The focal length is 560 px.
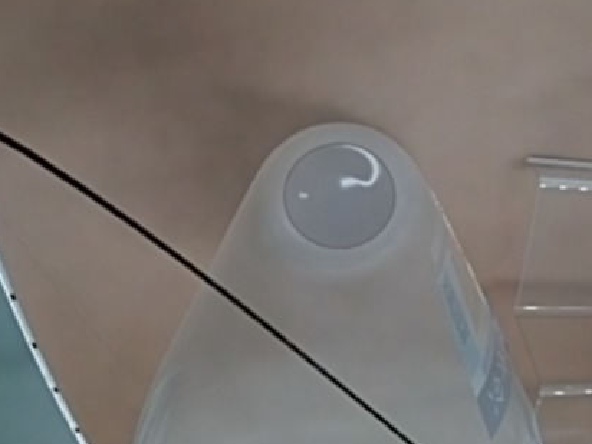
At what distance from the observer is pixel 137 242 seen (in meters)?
0.331

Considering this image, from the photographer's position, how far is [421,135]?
0.956ft

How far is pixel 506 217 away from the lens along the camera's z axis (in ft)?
0.996

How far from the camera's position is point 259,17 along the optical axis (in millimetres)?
277

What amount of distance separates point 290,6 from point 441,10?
79 millimetres

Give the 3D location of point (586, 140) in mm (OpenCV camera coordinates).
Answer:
(163, -44, 283)

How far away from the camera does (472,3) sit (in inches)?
10.37

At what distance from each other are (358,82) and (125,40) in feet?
0.427

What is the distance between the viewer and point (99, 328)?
0.357 metres

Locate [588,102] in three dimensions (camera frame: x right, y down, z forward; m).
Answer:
(0.162, -0.064, 0.275)

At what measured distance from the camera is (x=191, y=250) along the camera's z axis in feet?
1.079

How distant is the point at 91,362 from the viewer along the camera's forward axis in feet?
1.210

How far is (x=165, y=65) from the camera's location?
291 mm

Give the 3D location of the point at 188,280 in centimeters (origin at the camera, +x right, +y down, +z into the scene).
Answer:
(-6.5, 3.6, 33.6)
